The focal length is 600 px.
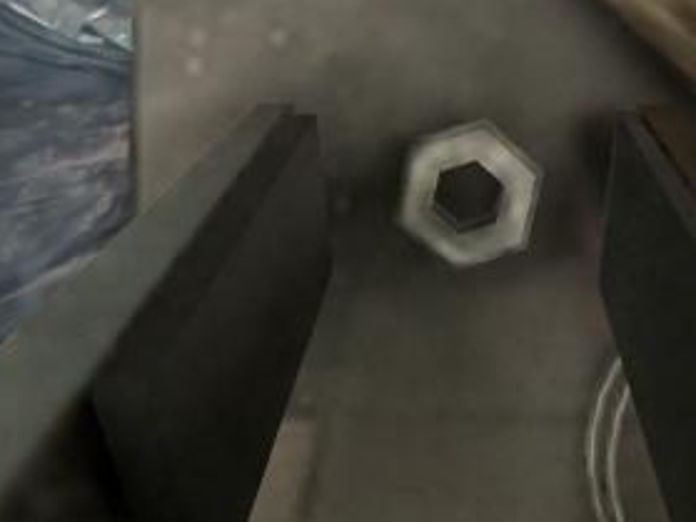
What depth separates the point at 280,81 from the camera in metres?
0.086

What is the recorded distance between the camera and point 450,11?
0.079 meters

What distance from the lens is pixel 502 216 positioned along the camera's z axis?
7.8 centimetres

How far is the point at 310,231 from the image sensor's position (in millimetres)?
70

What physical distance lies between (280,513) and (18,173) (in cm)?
73.2

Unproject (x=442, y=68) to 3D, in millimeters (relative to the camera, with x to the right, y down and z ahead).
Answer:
(14, -28, 81)

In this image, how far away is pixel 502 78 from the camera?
0.263 ft

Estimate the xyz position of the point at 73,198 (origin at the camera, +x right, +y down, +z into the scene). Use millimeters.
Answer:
(-333, -93, 826)

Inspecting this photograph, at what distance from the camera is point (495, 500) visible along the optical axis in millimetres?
99

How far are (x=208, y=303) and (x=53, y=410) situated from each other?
0.44 inches

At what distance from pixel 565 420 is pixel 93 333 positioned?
7.4 cm

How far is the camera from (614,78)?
0.077 meters

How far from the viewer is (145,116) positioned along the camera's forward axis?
9.2 cm

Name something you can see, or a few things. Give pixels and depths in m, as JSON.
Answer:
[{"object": "metal hex nut", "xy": [432, 231], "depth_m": 0.081}]
